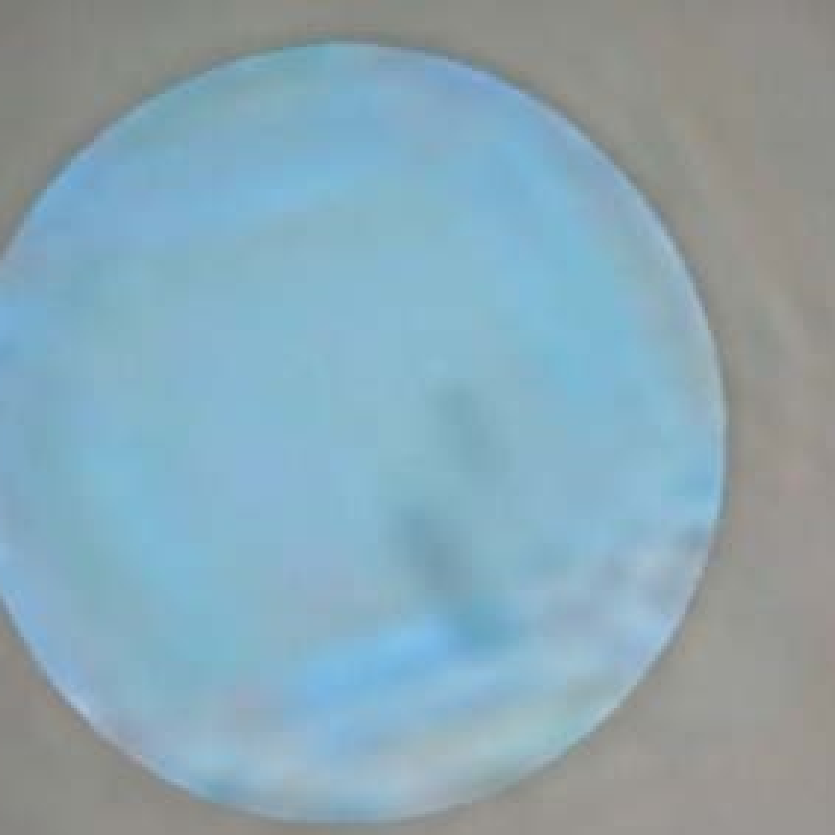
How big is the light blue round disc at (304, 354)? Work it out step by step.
Actual span ≈ 7.8 cm
Edge pixels: (170, 85), (518, 781)
Apparent span = √((518 − 170)² + (781 − 85)²) = 778 px
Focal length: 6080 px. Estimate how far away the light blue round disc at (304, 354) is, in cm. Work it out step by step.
Distance from the camera = focal length × actual span / apparent span = 6080 × 7.8 / 778 = 61.0 cm
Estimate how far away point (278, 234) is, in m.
0.605
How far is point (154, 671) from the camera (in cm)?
59.9
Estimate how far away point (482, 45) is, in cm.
61.0
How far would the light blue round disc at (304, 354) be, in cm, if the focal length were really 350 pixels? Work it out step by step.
Distance from the camera = focal length × actual span / apparent span = 350 × 7.8 / 778 = 3.5 cm
